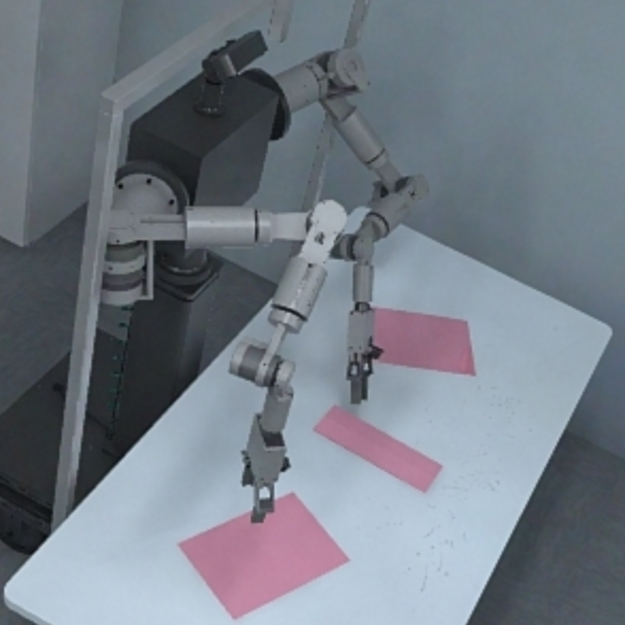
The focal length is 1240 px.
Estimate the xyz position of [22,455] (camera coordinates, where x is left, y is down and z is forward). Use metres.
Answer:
(0.710, 0.353, 3.098)

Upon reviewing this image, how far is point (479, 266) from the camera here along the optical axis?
11.307 feet

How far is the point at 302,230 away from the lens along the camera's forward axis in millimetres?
2261

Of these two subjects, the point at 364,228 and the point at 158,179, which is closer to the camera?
the point at 158,179

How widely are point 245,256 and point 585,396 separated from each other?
1298 mm

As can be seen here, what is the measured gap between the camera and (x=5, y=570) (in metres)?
3.342

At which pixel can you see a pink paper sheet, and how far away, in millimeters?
(251, 555), 2549 millimeters

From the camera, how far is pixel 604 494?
3999 millimetres

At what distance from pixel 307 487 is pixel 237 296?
5.606ft

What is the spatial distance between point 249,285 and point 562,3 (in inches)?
61.36

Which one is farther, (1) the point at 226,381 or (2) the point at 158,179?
(1) the point at 226,381

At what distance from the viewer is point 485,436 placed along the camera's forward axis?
9.674 feet

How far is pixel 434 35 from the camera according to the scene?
11.918ft

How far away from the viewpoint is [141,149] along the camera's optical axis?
246.5cm

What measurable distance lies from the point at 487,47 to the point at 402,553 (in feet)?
5.330

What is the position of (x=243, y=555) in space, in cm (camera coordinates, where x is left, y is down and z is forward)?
(14.0, 49.9, 254.5)

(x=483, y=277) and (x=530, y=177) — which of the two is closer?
(x=483, y=277)

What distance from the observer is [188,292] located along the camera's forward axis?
2.748 m
